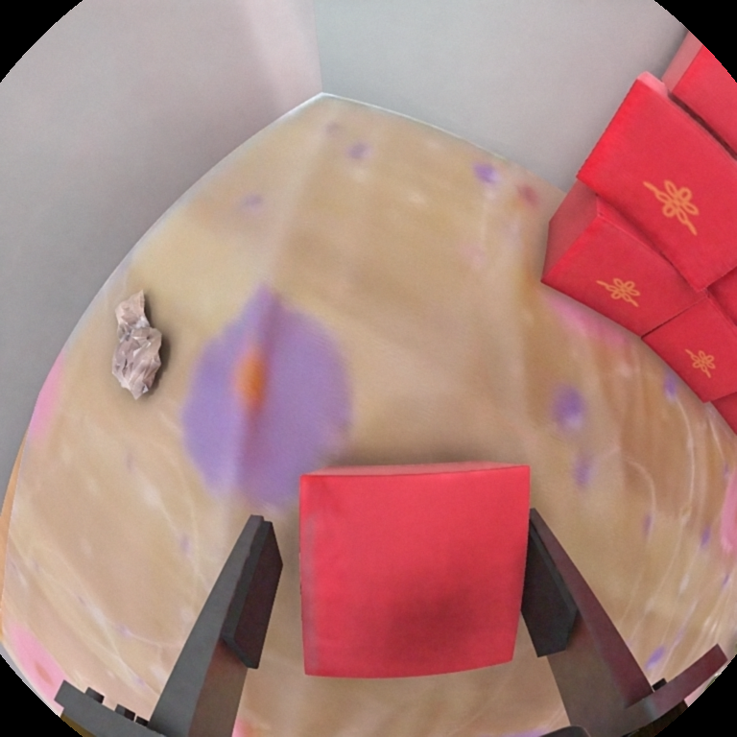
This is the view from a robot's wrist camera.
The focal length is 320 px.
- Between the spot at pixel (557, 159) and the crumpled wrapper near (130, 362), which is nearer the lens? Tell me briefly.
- It's the crumpled wrapper near (130, 362).
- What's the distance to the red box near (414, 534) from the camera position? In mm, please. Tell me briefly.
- It's 77 mm away.
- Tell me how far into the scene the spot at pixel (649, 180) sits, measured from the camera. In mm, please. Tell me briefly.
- 74 mm or so.
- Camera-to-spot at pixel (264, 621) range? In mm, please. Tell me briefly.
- Roughly 67 mm.
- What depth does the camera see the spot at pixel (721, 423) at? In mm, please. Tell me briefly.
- That's 126 mm.
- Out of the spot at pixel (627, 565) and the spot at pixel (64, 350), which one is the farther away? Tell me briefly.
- It's the spot at pixel (64, 350).
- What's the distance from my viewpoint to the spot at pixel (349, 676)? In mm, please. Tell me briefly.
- Depth: 65 mm.
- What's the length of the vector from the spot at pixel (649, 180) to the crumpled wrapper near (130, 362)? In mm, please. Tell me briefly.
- I'd say 234 mm.
